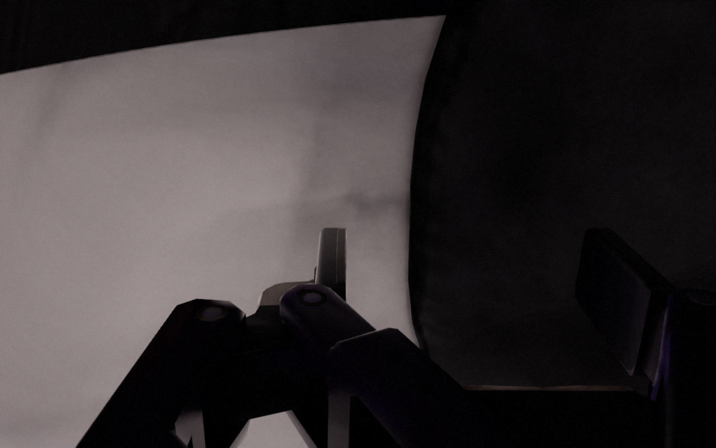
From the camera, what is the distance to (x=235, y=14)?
913 millimetres

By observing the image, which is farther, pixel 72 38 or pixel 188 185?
pixel 72 38

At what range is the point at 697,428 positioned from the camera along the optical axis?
0.08 meters

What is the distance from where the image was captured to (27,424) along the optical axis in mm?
206

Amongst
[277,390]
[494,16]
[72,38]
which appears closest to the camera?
[277,390]

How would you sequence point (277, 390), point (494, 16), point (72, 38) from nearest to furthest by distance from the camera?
point (277, 390) < point (494, 16) < point (72, 38)

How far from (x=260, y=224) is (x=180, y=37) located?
0.80 m

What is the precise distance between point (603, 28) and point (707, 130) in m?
0.05

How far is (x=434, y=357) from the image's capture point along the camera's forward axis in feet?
0.67

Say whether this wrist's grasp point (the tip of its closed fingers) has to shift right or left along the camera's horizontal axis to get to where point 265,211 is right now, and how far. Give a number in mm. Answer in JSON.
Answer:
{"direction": "left", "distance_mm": 58}

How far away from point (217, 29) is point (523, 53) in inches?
31.32

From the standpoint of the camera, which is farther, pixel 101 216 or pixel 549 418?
pixel 101 216

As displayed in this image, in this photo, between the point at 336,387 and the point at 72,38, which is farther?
the point at 72,38

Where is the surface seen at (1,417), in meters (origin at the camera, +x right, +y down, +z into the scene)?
(-0.118, 0.064, 0.205)

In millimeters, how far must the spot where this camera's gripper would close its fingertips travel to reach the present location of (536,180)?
46

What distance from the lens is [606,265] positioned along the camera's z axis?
153mm

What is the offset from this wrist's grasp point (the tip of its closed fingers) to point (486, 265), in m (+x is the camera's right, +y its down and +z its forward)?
(0.014, 0.006, 0.029)

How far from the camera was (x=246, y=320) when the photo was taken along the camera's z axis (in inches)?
4.88

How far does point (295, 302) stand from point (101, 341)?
4.52 inches

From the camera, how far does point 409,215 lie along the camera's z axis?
0.20 meters

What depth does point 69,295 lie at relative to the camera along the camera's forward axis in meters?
0.20

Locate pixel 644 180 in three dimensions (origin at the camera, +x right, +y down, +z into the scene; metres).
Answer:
(0.093, -0.014, 0.202)

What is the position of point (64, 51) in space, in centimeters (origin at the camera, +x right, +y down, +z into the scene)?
(-43.0, -25.1, 90.9)

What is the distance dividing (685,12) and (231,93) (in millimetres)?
147

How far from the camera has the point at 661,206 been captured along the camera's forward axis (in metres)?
0.20

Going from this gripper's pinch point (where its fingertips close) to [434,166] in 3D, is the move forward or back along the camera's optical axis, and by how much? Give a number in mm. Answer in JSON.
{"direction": "forward", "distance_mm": 26}

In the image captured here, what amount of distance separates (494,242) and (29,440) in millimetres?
167
